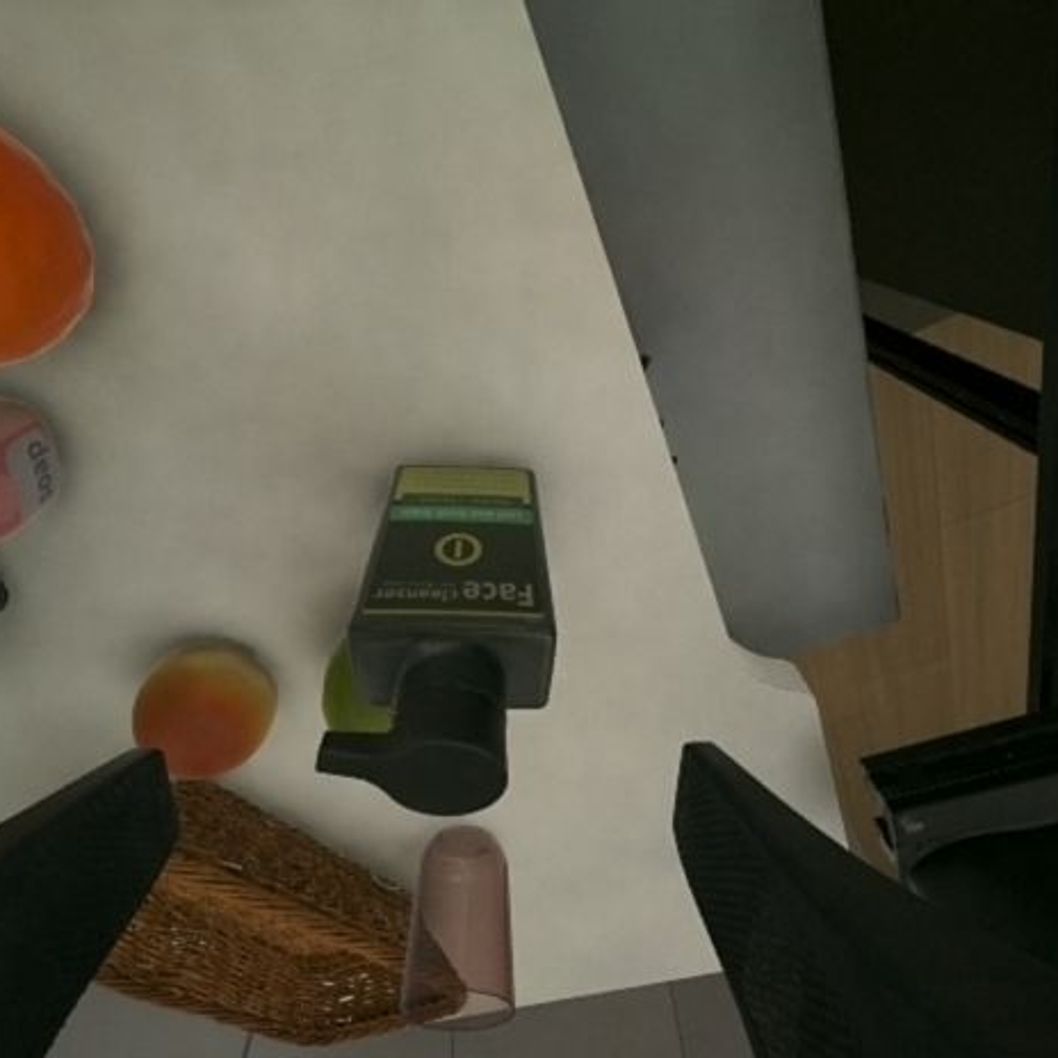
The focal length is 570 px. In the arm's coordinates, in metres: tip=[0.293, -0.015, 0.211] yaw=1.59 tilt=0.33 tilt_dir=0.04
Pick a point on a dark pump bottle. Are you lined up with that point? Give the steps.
Dark pump bottle: pixel (466, 564)
Spot straight below the gripper: (459, 454)
Gap right in the image: about 0.005 m
Gap up in the image: about -0.004 m
Image right, in the arm's axes = (cos(yaw), sin(yaw)) = (cos(1.59), sin(1.59)) = (-0.019, 1.000)
Image up, in the arm's axes = (-sin(yaw), cos(yaw)) = (-1.000, -0.019)
Move = gap right * image right + gap up * image up = 0.005 * (-0.019, 1.000) + (-0.004) * (-1.000, -0.019) = (0.004, 0.005) m
Target = tip + move = (0.293, -0.015) + (0.004, 0.005) = (0.297, -0.010) m
Distance to move = sqrt(0.004^2 + 0.005^2) = 0.006 m
Lined up (within 0.02 m)? 0.006 < 0.02, so yes
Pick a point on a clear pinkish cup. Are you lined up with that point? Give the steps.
Clear pinkish cup: pixel (466, 942)
Spot straight below the gripper: (459, 454)
Gap right in the image: about -0.004 m
Gap up in the image: about -0.279 m
Image right, in the arm's axes = (cos(yaw), sin(yaw)) = (cos(1.59), sin(1.59)) = (-0.019, 1.000)
Image up, in the arm's axes = (-sin(yaw), cos(yaw)) = (-1.000, -0.019)
Move = gap right * image right + gap up * image up = -0.004 * (-0.019, 1.000) + (-0.279) * (-1.000, -0.019) = (0.279, 0.001) m
Target = tip + move = (0.293, -0.015) + (0.279, 0.001) = (0.572, -0.014) m
Distance to move = sqrt(0.279^2 + 0.001^2) = 0.279 m
Lined up (within 0.02 m)? 0.279 >= 0.02, so no
